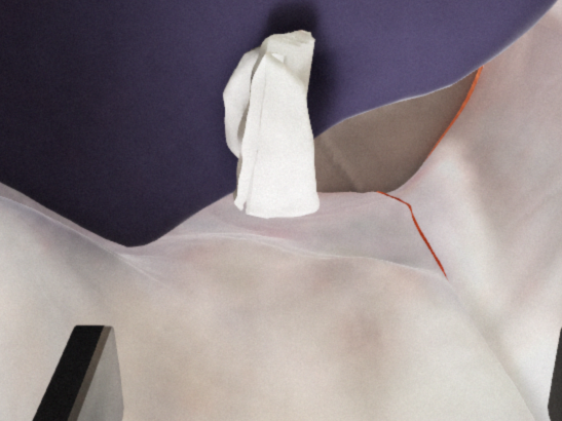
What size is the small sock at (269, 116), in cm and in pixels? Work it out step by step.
Actual span ≈ 8.0 cm
Opposite edges: (267, 38), (273, 217)
Apparent span = √((273 − 267)² + (217 − 38)²) = 179 px
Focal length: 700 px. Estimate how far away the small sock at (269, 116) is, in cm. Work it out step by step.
Distance = focal length × actual span ÷ apparent span = 700 × 8.0 ÷ 179 = 31.3 cm
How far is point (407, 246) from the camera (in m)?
0.482
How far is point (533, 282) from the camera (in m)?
0.367
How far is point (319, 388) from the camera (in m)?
0.367
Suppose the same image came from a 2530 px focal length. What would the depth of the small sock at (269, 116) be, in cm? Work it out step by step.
Distance = focal length × actual span ÷ apparent span = 2530 × 8.0 ÷ 179 = 113.1 cm
